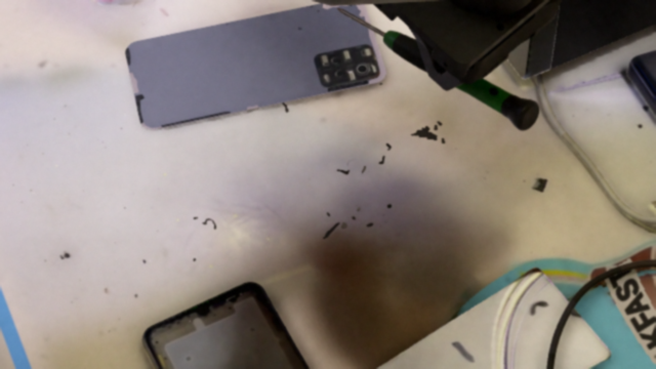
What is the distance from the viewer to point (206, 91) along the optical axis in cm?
116.1

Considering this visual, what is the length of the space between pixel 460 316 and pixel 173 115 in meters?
0.23

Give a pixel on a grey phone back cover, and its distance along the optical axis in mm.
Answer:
(257,79), 1164 mm

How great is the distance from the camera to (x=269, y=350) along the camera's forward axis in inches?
41.33

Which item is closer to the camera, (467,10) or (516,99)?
(467,10)

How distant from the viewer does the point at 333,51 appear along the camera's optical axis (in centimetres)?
117.4

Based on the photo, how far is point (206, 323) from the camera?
41.75 inches

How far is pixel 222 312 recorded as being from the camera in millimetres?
1064

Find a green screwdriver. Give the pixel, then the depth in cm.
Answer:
(522,111), 95.4 cm

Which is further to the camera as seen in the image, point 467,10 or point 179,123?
point 179,123

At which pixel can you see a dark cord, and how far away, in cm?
(571, 304), 106.1 cm

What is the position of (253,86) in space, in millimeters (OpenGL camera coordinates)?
(-47, 62, -1161)

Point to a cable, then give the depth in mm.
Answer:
(651, 219), 1084 mm

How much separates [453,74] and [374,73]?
10.97 inches

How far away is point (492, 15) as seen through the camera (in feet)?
2.92

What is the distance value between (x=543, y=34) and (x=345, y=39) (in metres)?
0.14

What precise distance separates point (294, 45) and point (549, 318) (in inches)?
10.00

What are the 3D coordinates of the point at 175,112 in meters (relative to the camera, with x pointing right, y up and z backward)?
(-0.096, 0.046, -1.152)

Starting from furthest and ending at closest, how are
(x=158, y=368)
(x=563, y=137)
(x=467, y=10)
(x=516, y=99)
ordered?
(x=563, y=137) → (x=158, y=368) → (x=516, y=99) → (x=467, y=10)

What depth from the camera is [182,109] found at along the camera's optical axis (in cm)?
115.4

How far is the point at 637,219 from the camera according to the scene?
43.08 inches
